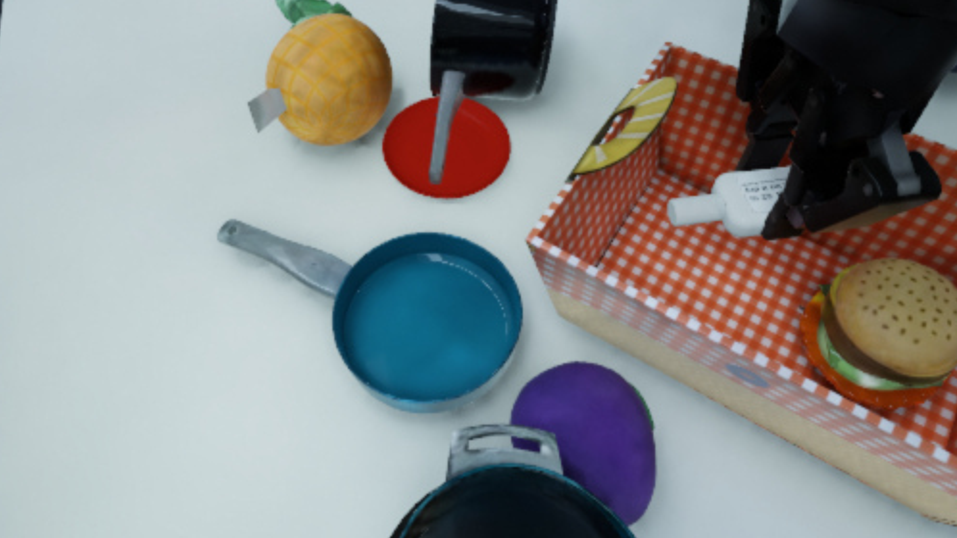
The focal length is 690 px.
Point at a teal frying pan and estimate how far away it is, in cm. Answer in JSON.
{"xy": [406, 294], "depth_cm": 44.7}
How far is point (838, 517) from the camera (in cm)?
36.2
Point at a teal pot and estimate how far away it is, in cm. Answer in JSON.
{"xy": [548, 458], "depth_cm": 30.9}
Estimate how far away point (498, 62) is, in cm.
48.0
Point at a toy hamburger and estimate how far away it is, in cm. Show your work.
Location: (911, 325)
Endpoints: (832, 384), (941, 274)
Span in the image = sqrt((941 - 832)^2 + (384 - 274)^2) = 155 px
Physical span ≈ 8.0 cm
Distance = focal length * physical span / span in the image = 690 * 8.0 / 155 = 35.6 cm
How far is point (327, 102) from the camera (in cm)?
47.1
